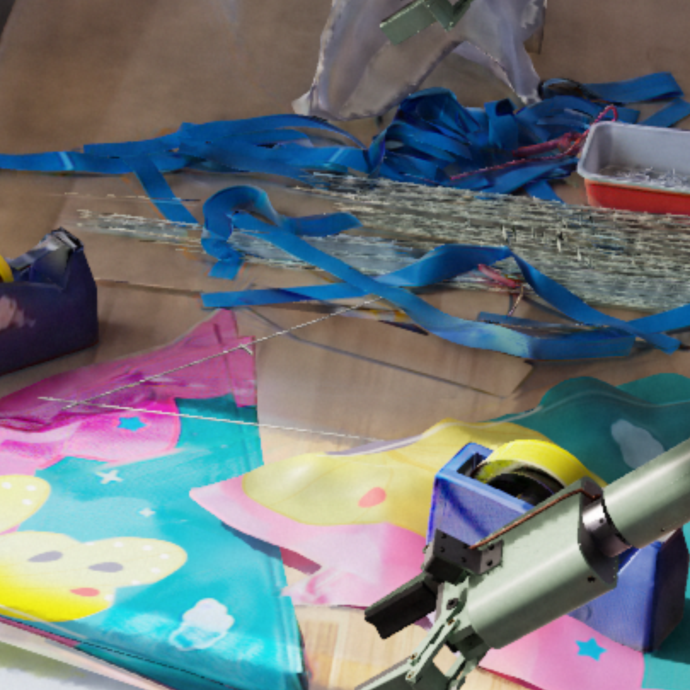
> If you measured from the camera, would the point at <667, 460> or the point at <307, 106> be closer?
point at <667, 460>
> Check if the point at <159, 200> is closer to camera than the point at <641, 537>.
no
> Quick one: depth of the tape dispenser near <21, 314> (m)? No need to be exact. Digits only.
3.2
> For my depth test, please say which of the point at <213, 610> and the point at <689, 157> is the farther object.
point at <689, 157>
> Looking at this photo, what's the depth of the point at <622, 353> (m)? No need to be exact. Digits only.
3.3
